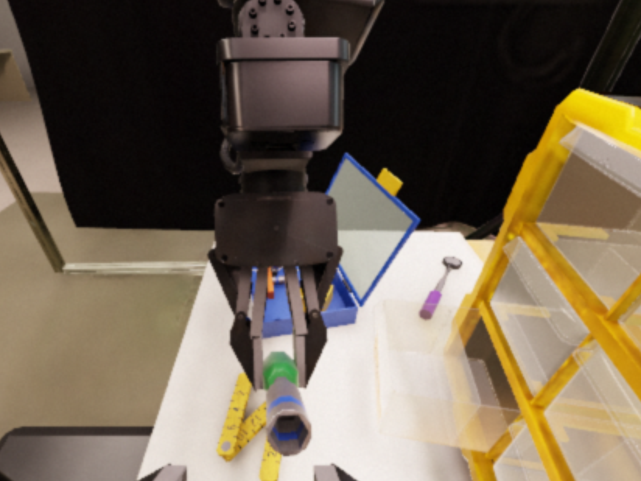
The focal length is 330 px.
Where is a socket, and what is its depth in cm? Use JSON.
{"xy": [293, 427], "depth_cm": 16.2}
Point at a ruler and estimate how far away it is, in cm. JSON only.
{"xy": [231, 442], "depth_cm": 33.8}
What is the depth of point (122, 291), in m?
1.466
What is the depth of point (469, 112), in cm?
152.5
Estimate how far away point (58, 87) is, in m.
1.448
